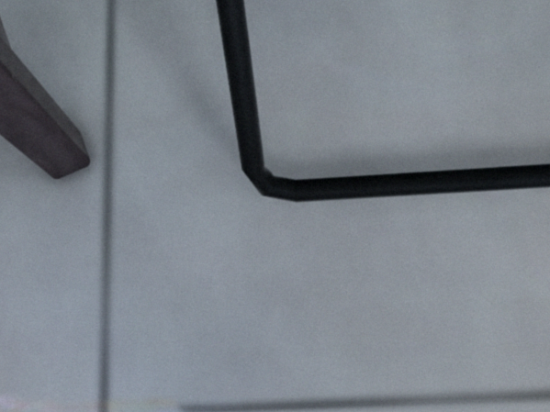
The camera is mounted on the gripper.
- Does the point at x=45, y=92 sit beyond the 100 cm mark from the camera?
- no
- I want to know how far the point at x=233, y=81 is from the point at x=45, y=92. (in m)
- approx. 0.155 m
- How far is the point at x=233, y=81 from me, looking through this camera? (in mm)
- approx. 608 mm
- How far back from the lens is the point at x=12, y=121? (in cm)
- approx. 63.1 cm
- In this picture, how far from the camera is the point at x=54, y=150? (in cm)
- approx. 68.4 cm
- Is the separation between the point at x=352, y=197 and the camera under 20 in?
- no
